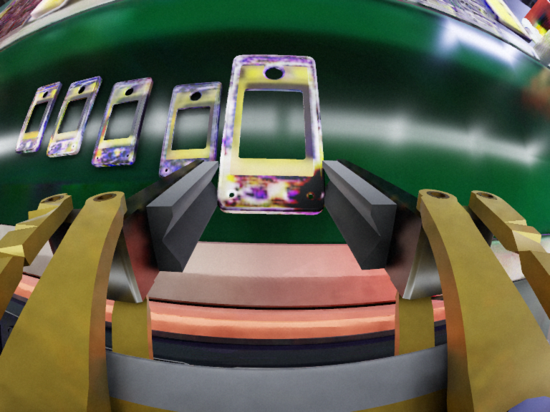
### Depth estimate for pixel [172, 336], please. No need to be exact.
Approx. 10 centimetres

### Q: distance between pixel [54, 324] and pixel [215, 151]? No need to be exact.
Approx. 22 centimetres

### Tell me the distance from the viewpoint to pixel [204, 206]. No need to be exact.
Approx. 11 centimetres

